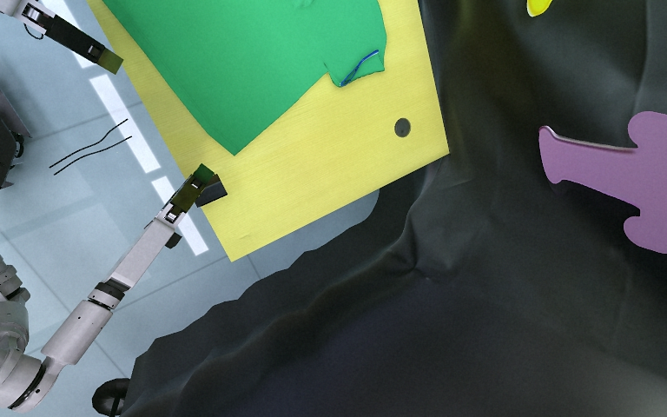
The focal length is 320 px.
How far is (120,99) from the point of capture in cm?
132.5

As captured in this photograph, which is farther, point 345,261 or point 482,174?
point 345,261

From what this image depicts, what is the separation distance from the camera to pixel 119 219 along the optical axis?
1.434 m

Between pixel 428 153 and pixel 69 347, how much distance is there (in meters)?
1.000

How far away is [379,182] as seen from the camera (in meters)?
1.022

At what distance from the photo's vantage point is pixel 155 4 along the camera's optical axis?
69.9 cm

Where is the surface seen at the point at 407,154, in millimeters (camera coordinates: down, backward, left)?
(-175, -1032, -239)

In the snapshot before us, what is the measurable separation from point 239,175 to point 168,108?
8.92 inches

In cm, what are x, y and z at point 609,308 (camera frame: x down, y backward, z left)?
(20.2, -64.5, -55.5)

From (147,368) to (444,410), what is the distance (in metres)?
1.349

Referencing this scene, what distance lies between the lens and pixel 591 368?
66.0 cm

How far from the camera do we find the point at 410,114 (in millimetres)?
999

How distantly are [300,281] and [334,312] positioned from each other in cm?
58.0

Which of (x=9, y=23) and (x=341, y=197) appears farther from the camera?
(x=9, y=23)

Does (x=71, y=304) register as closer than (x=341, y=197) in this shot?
No

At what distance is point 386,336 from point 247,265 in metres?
1.039

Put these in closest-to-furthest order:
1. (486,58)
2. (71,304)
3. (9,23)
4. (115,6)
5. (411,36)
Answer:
(115,6)
(486,58)
(411,36)
(9,23)
(71,304)

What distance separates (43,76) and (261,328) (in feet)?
4.234

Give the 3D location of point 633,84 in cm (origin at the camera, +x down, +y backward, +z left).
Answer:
(-19.9, -51.5, -48.2)

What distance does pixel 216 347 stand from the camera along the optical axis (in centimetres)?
135.8

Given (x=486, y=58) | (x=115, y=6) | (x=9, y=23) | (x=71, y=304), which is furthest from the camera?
(x=71, y=304)

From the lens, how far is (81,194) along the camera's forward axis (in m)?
1.358

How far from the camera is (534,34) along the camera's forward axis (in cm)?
64.0
